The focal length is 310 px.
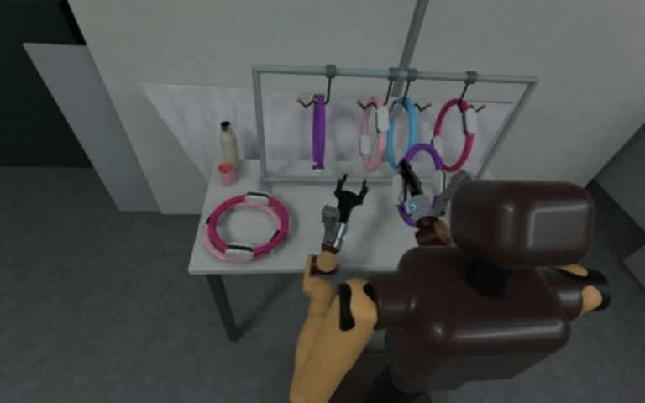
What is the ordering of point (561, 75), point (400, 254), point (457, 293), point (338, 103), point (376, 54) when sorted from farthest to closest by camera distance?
point (561, 75) → point (376, 54) → point (338, 103) → point (400, 254) → point (457, 293)

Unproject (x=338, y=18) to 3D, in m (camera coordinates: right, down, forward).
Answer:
(0.064, -0.757, 1.305)

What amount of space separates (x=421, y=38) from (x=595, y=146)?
138.3 cm

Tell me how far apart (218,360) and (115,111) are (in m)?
1.331

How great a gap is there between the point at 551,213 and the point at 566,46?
1539 millimetres

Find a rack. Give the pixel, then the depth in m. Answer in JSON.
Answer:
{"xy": [305, 70], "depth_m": 0.982}

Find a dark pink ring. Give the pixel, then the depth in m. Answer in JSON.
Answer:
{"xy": [470, 122], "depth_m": 1.080}

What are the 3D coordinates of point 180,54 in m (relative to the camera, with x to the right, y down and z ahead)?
(-0.618, -0.636, 1.366)

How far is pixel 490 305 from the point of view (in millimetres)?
502

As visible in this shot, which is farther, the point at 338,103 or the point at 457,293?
the point at 338,103

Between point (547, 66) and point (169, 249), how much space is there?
2267mm

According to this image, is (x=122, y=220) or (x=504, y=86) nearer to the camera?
(x=504, y=86)

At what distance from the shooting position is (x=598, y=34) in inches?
55.98

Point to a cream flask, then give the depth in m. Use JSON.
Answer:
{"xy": [233, 154], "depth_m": 1.325}

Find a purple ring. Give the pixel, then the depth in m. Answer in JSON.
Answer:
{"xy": [438, 180], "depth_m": 1.117}

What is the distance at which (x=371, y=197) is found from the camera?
1337 millimetres

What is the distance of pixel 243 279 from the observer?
71.86 inches

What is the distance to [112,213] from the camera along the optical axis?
6.827 ft

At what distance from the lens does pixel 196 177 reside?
1875mm

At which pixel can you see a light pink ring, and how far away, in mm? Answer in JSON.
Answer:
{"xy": [208, 243], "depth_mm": 1080}

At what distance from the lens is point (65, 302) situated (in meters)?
1.654

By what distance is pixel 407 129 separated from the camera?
1.460 metres
